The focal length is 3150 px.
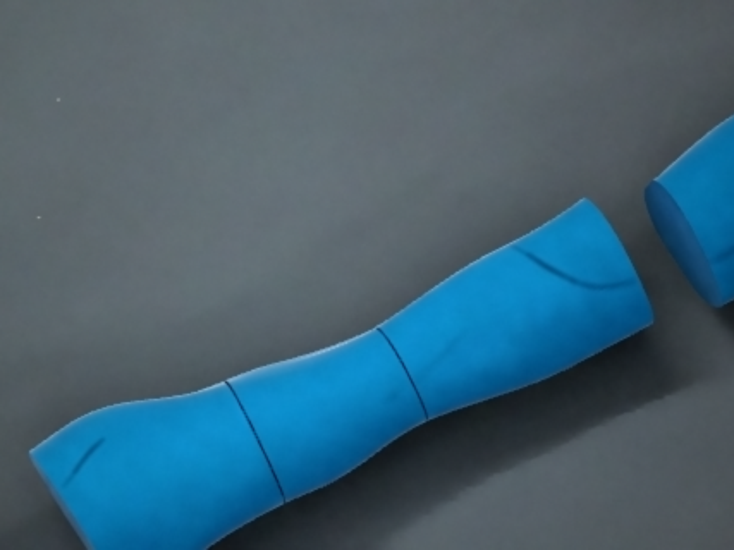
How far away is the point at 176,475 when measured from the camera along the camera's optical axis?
0.523m

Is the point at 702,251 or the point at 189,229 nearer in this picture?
the point at 702,251

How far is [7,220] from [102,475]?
7.6 centimetres

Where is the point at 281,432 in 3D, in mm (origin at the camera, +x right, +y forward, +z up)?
(-14, 528, -26)

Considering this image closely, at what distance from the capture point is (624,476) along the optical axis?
0.543 m

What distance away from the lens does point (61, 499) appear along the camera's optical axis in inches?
20.76

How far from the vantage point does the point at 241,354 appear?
562 millimetres

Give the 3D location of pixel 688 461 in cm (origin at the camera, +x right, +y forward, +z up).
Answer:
(5.5, 54.3, -3.2)

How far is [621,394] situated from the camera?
0.550 m

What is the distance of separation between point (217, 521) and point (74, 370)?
0.051 meters

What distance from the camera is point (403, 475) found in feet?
1.797

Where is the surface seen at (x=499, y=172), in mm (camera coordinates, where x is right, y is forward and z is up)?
(24, 572, 19)

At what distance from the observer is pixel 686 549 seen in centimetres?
53.6

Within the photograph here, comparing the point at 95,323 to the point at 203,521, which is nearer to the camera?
the point at 203,521

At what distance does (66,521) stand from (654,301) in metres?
0.111

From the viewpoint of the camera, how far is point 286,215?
1.881 ft

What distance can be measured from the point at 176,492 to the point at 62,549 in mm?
36

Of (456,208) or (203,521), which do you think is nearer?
(203,521)

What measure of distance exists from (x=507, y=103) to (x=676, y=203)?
53 mm

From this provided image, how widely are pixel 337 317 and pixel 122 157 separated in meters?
0.053

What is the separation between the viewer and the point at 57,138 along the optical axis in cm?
58.6
